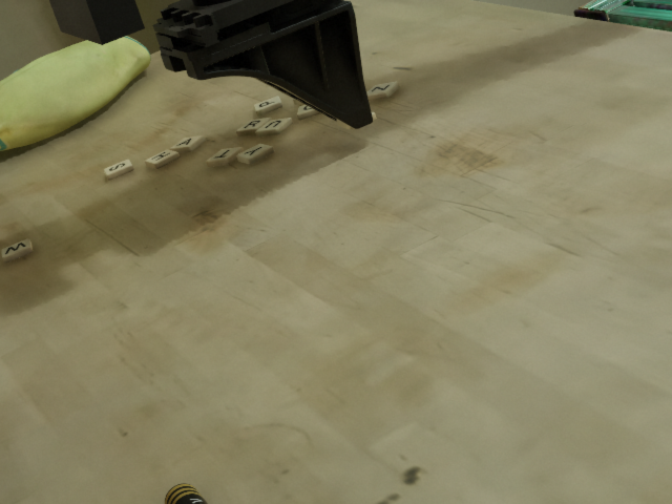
Distance of the point at (329,214) relative to the yellow pencil case at pixel (69,95)? Measure in m. Tell me briefly.

About 0.431 meters, straight-line.

How far is the yellow pencil case at pixel (69,95) from me, looking through this camera? Measure in m. Answer in a sentence.

The yellow pencil case at pixel (69,95) sits about 1.245 meters away.

depth from camera for the point at (477,419)
Measure in m. Tell me briefly.

Depth: 0.612 meters.

